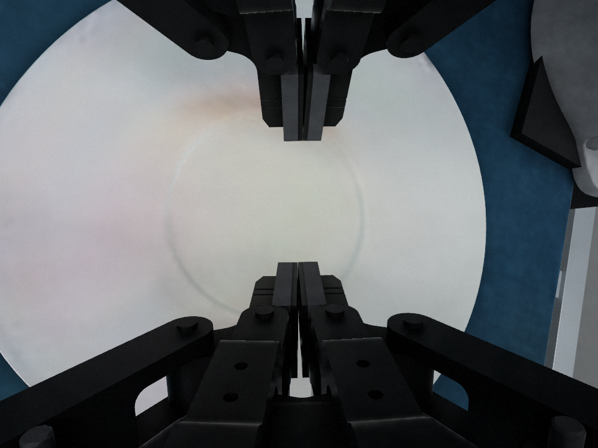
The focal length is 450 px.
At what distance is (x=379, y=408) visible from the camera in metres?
0.070

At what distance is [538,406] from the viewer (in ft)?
0.261

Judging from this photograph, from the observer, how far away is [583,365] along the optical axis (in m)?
1.221

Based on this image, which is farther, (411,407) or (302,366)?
(302,366)

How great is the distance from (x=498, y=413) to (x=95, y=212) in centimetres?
14.8

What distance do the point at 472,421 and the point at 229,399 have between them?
5.0cm

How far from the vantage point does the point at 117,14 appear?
0.561ft

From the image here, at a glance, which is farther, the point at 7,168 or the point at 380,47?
the point at 7,168

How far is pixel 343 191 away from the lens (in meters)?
0.211

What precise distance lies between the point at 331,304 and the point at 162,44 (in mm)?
130

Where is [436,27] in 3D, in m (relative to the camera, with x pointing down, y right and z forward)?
(-0.050, 0.035, 0.113)

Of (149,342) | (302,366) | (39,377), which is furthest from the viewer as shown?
(39,377)

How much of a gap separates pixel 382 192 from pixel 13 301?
155 millimetres

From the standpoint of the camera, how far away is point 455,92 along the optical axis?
241 mm

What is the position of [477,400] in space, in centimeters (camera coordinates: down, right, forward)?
(3.5, 3.5, 8.9)

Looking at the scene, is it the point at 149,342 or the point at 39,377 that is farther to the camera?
the point at 39,377

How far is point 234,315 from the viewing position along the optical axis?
0.615 ft

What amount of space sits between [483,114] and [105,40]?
19.0cm

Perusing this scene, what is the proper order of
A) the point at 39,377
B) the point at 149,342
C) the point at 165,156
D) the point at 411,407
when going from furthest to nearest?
the point at 165,156 > the point at 39,377 > the point at 149,342 > the point at 411,407

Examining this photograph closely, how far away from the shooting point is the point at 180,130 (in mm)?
184

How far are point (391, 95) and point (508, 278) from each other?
4.67 inches

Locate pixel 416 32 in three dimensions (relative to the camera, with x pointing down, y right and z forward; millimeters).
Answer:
(-49, 30, 115)

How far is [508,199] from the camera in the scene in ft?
0.817
